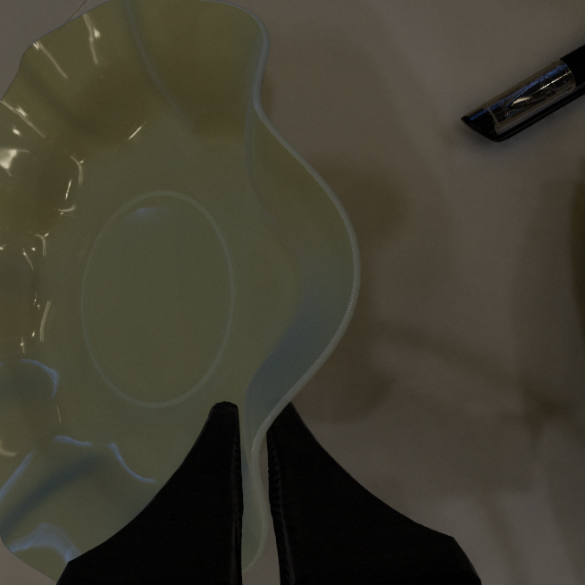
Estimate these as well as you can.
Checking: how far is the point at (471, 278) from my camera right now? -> around 137 mm
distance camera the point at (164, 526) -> around 61 mm
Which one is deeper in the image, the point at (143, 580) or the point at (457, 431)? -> the point at (457, 431)
